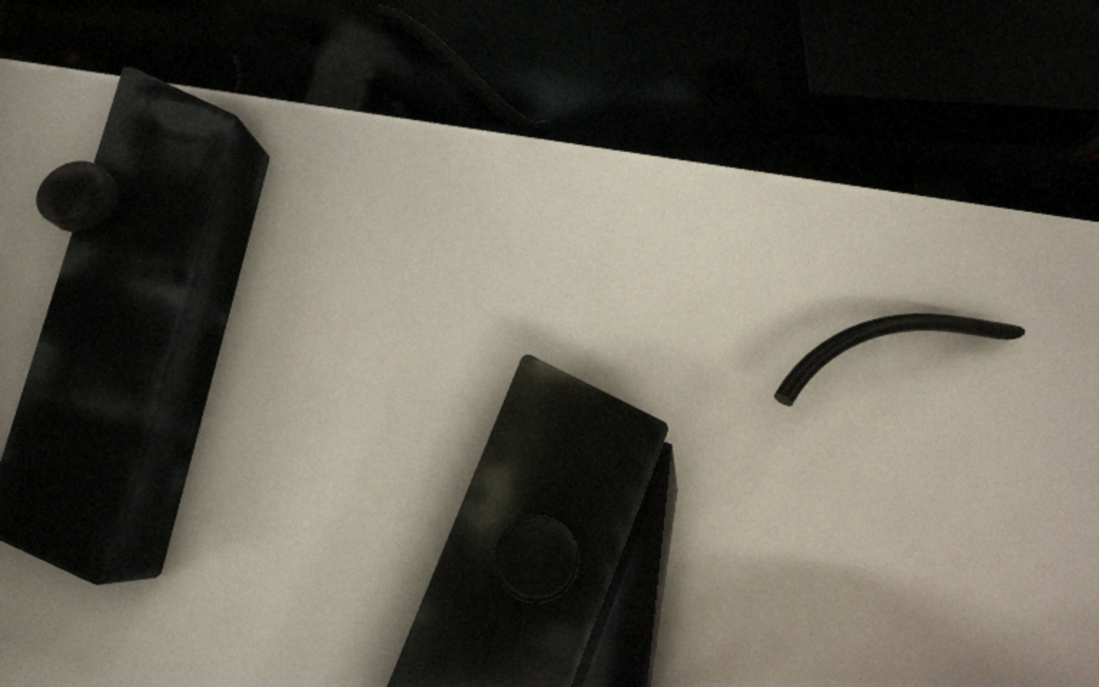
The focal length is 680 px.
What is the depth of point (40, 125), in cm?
21.7
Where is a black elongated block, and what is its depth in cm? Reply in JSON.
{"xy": [86, 448], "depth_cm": 16.1}
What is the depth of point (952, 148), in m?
0.99
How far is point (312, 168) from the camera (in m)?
0.21
